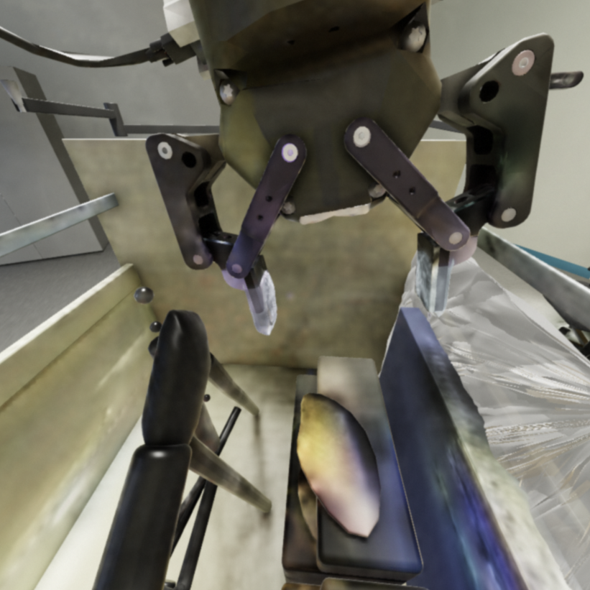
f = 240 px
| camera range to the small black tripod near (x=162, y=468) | 0.071 metres |
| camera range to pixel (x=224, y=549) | 0.215 metres |
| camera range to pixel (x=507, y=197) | 0.088 metres |
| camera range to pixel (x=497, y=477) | 0.117 metres |
